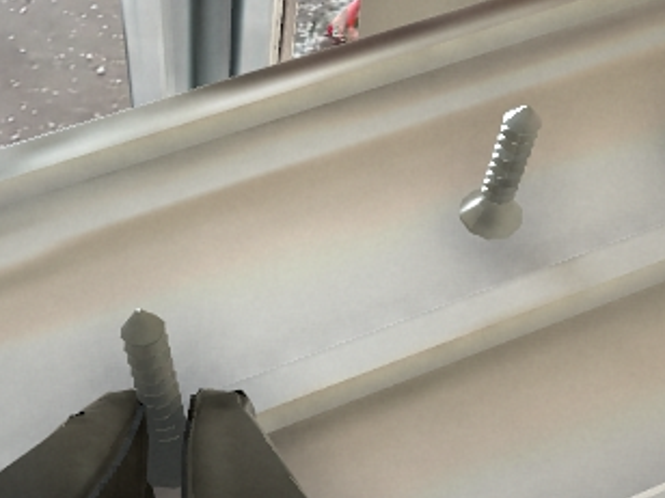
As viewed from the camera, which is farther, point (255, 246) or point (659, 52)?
point (659, 52)

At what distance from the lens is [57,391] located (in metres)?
0.09

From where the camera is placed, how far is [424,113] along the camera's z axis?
12.0 cm

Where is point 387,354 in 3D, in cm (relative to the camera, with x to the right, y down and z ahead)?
(0.6, 1.2, 9.4)

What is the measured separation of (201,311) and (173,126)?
1.07 inches

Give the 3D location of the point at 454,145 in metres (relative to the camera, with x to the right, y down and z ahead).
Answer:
(0.016, -0.014, 0.116)

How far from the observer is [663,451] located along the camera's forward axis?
0.308ft

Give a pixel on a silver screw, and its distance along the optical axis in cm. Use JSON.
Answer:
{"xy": [501, 212], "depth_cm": 10.2}

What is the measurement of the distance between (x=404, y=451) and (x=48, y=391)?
4.0 centimetres

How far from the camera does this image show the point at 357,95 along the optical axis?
0.397ft

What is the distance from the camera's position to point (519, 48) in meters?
0.13

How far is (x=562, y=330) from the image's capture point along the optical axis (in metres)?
0.10

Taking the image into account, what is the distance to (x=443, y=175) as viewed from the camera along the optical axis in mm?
113

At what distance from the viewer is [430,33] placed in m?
0.12

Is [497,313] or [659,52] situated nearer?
[497,313]

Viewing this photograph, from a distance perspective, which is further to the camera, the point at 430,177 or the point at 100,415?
the point at 430,177

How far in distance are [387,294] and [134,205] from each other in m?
0.03

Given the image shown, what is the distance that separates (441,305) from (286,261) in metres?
0.02
